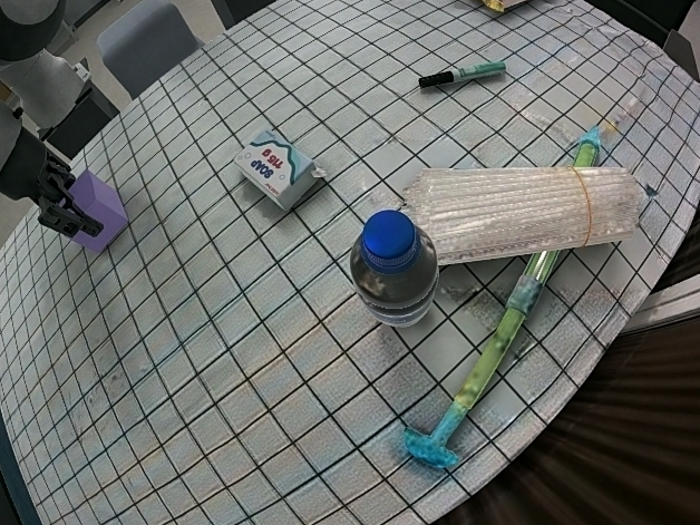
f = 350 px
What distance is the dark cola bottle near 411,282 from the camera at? 19.2 cm
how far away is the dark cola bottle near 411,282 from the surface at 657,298 35.5 cm
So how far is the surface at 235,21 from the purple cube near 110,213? 56.0 cm
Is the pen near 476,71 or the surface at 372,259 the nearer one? the surface at 372,259
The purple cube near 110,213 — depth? 37.9 cm
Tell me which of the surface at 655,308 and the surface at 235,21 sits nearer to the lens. the surface at 655,308
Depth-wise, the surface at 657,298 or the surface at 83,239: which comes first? the surface at 657,298
